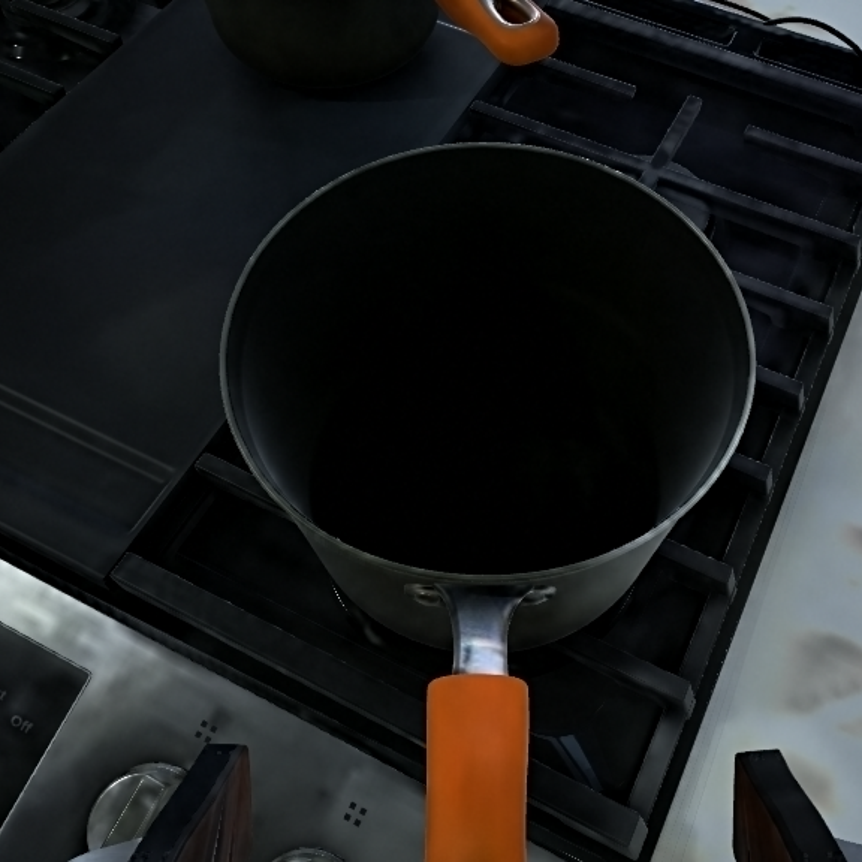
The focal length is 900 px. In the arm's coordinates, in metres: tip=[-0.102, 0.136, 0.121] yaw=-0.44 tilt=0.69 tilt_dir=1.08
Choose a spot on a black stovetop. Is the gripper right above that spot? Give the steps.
Black stovetop: pixel (775, 304)
Spot straight below the gripper: (490, 803)
Offset right in the picture ~ 0.161 m
Offset up in the picture ~ 0.288 m
Picture right, in the arm's axes = (cos(yaw), sin(yaw)) = (cos(-0.44), sin(-0.44)) = (0.905, -0.426)
Picture up, in the arm's axes = (-sin(yaw), cos(yaw)) = (0.426, 0.905)
Move = offset right * picture right + offset up * picture up = 0.161 * (0.905, -0.426) + 0.288 * (0.426, 0.905) = (0.268, 0.192) m
New position = tip + move = (-0.102, 0.136) + (0.268, 0.192) = (0.166, 0.328) m
Length of the move = sqrt(0.268**2 + 0.192**2) = 0.330 m
Lined up (within 0.02 m)? 0.330 >= 0.02, so no
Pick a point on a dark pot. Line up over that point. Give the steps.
Dark pot: pixel (452, 407)
Spot straight below the gripper: (490, 803)
Offset right in the picture ~ -0.019 m
Offset up in the picture ~ 0.210 m
Picture right, in the arm's axes = (cos(yaw), sin(yaw)) = (cos(-0.44), sin(-0.44)) = (0.905, -0.426)
Picture up, in the arm's axes = (-sin(yaw), cos(yaw)) = (0.426, 0.905)
Move = offset right * picture right + offset up * picture up = -0.019 * (0.905, -0.426) + 0.210 * (0.426, 0.905) = (0.072, 0.198) m
New position = tip + move = (-0.102, 0.136) + (0.072, 0.198) = (-0.030, 0.334) m
Length of the move = sqrt(0.072**2 + 0.198**2) = 0.211 m
Lined up to begin with (within 0.02 m)? 0.211 >= 0.02, so no
